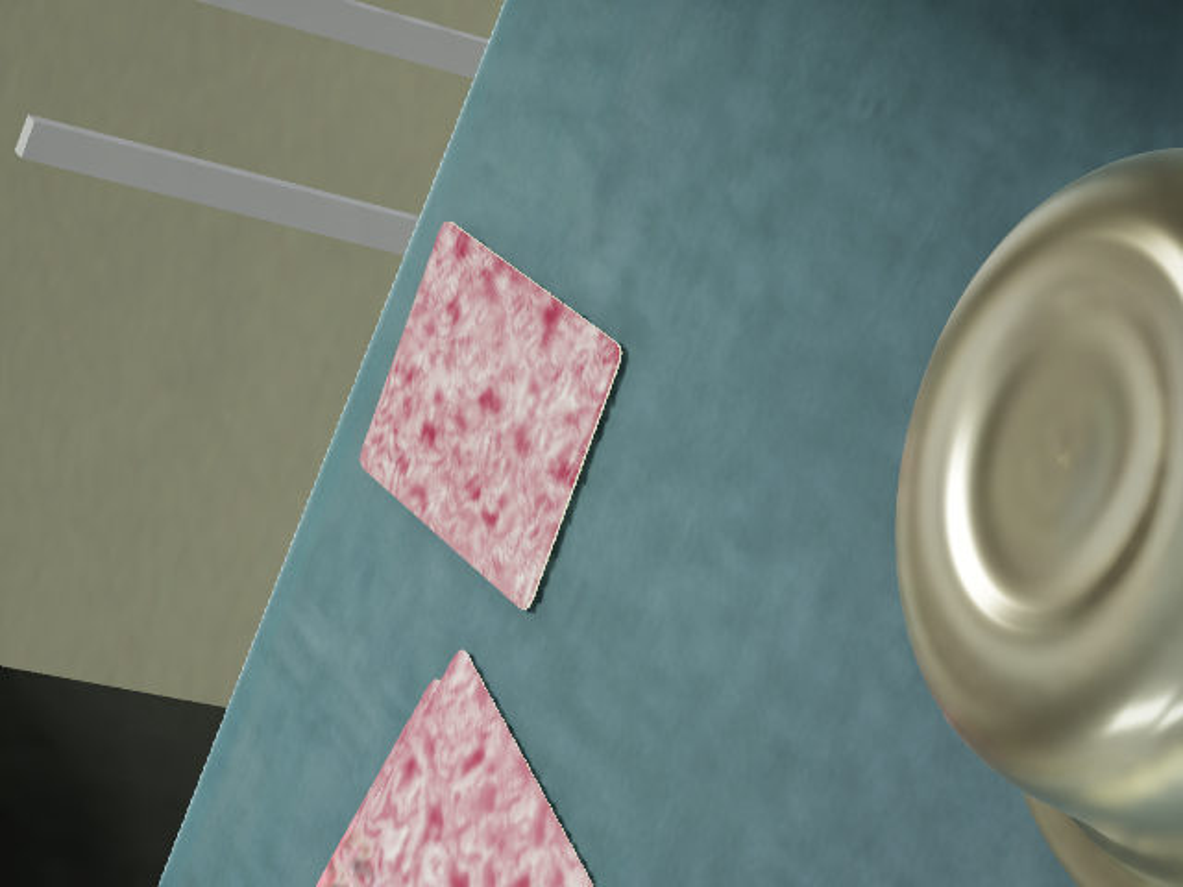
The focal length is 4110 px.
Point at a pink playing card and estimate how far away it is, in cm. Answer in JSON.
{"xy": [475, 416], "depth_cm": 84.0}
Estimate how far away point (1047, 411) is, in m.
0.61
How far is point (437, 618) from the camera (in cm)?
84.1
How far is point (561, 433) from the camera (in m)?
0.81
